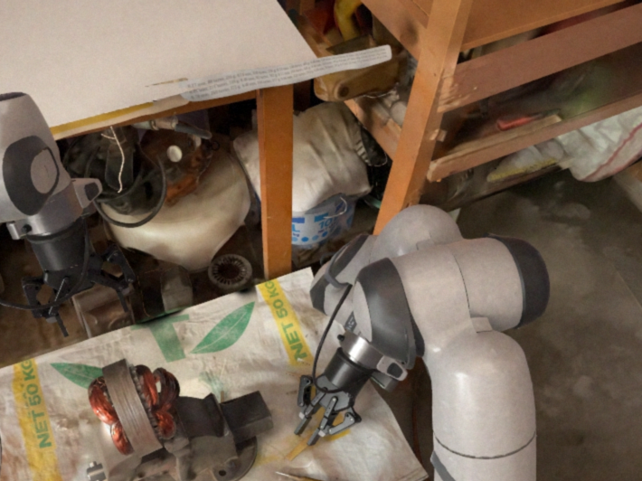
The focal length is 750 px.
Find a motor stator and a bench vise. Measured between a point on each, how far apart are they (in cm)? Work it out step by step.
Motor stator: pixel (144, 421), depth ≈ 109.3 cm
Bench vise: pixel (226, 438), depth ≈ 127.1 cm
Gap in the image plane ≈ 10.7 cm
Depth gap = 127.1 - 109.3 = 17.8 cm
Total distance = √(gap in the image plane² + depth gap²) = √(10.7² + 17.8²) = 20.8 cm
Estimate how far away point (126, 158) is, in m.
1.417
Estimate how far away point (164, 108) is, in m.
1.197
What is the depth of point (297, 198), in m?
1.705
